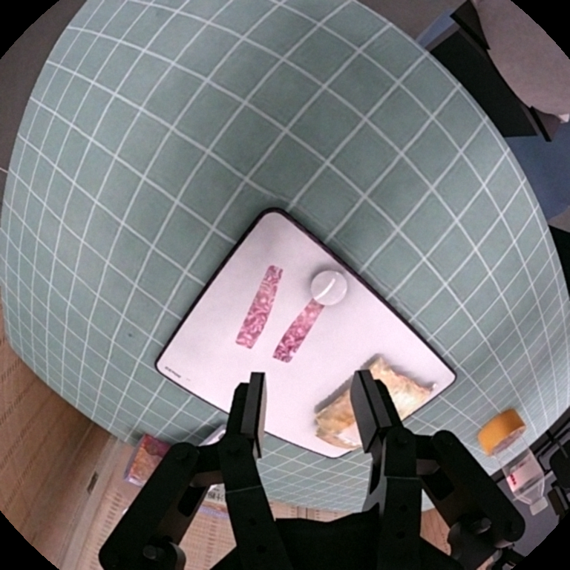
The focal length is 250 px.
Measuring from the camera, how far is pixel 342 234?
0.629 feet

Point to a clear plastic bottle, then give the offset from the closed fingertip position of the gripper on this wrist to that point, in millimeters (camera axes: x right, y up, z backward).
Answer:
(516,447), offset (400, -238, -122)

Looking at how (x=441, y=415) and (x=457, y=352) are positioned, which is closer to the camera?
(x=457, y=352)

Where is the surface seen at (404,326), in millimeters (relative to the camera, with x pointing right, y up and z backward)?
(113, -40, -217)

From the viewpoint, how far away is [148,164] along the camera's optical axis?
0.170 meters

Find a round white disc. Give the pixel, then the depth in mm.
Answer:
(333, 284), 189 mm

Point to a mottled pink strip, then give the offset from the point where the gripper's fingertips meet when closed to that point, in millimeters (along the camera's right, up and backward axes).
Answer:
(272, 282), offset (-23, 54, -87)

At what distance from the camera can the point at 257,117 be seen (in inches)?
6.16

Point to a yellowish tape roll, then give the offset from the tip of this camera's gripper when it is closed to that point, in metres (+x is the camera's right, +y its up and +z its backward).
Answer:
(502, 421), offset (0.390, -0.201, -0.172)

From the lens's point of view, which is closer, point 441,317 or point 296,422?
point 441,317

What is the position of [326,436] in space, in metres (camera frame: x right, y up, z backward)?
(0.048, -0.175, -0.252)

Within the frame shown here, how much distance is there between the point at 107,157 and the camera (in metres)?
0.165

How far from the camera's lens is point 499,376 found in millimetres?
261

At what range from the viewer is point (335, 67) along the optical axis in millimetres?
137

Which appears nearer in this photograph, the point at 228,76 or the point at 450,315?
the point at 228,76

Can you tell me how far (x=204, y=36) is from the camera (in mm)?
124

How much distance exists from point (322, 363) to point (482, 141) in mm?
264

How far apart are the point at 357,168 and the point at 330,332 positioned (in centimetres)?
14.1

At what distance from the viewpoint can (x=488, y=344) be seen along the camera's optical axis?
0.771ft

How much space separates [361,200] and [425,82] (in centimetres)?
12.4

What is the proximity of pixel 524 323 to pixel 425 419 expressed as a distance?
197mm
